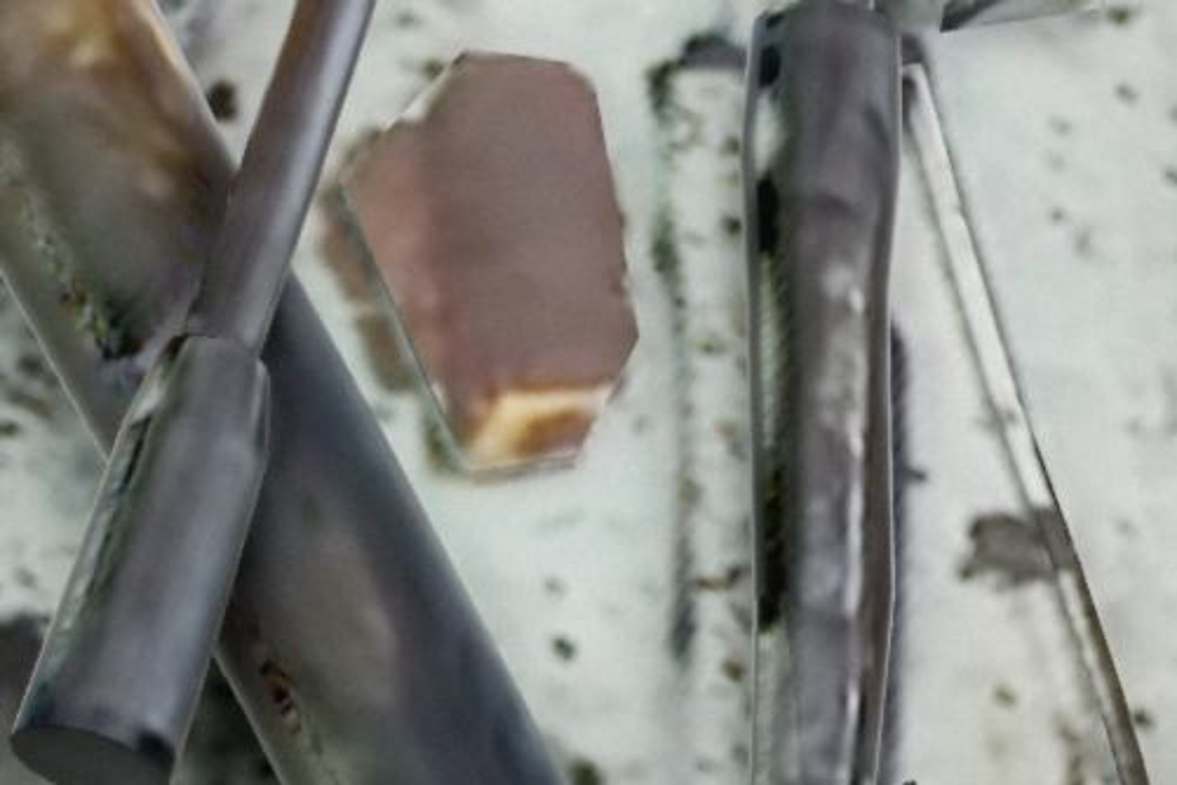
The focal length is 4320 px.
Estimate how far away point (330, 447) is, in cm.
48.0
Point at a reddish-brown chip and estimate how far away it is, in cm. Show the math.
Location: (503, 346)
Endpoints: (380, 280), (622, 236)
Apparent span = sqrt((622 - 380)^2 + (280 - 236)^2) = 246 px
Physical span: about 2.9 cm
Distance from the camera = focal length * physical span / apparent span = 4320 * 2.9 / 246 = 50.9 cm
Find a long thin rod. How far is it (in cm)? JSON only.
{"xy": [1060, 555], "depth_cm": 50.6}
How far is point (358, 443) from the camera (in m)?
0.483
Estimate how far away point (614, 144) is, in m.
0.525
